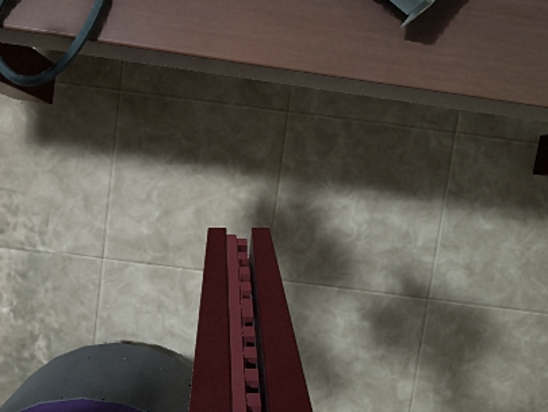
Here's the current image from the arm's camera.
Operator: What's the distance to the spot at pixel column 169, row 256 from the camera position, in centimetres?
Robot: 102 centimetres or so.
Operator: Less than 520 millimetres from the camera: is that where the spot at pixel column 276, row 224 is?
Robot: No
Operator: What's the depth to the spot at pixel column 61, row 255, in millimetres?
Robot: That's 984 millimetres.
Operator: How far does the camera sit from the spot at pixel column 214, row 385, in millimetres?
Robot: 65 millimetres from the camera.
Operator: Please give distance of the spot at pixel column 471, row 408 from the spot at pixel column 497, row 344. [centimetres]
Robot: Looks like 17 centimetres.
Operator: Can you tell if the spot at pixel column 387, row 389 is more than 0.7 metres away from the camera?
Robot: Yes
